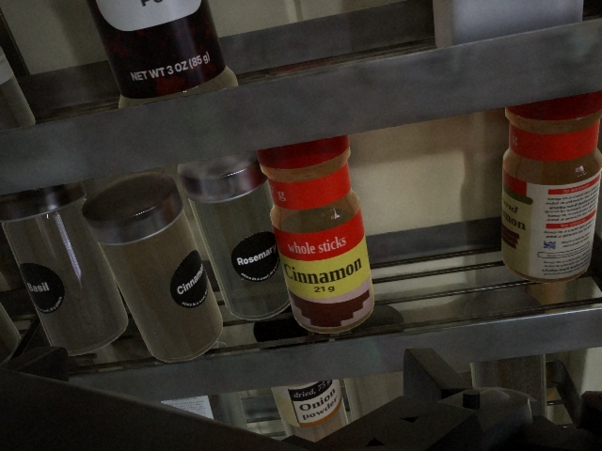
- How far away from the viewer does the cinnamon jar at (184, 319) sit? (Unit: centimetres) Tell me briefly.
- I'd say 27.4 centimetres.
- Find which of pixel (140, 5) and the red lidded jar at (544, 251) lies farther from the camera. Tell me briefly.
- The red lidded jar at (544, 251) sits farther back.
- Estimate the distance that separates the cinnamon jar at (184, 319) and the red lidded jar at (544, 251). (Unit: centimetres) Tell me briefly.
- ~18.3 centimetres
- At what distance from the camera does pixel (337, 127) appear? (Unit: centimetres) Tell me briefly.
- 20.1 centimetres from the camera.
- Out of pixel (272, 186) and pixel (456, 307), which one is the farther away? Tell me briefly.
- It would be pixel (456, 307).
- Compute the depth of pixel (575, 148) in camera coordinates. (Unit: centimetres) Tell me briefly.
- That's 24.7 centimetres.
